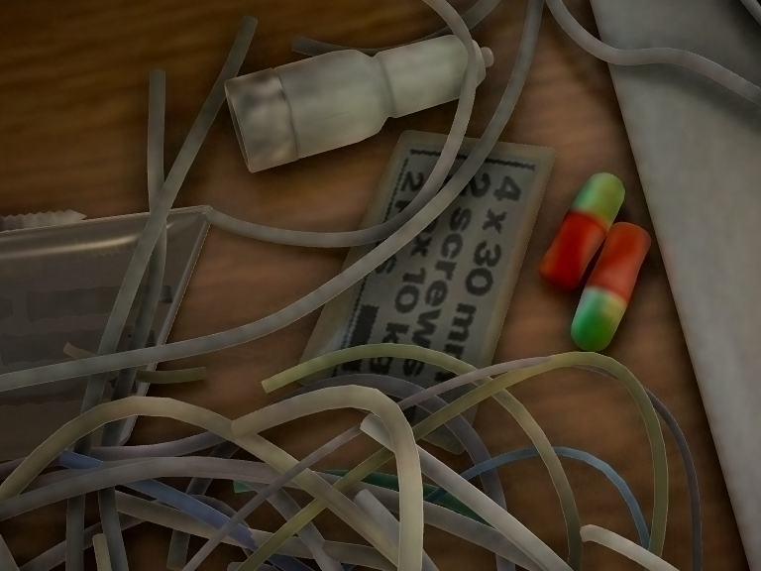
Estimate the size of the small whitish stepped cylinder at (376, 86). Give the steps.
True size ≈ 5.7 cm
Opposite edges: (235, 127), (467, 61)
Apparent size = sqrt((467 - 235)^2 + (127 - 61)^2) = 241 px
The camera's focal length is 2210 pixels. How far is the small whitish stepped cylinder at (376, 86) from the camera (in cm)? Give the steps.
Distance from the camera = focal length * true size / apparent size = 2210 * 5.7 / 241 = 52.3 cm
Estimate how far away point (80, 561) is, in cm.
47.3
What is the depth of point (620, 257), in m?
0.502
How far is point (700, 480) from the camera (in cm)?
49.3
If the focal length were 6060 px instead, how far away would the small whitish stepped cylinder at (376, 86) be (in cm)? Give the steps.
Distance from the camera = focal length * true size / apparent size = 6060 * 5.7 / 241 = 143.3 cm
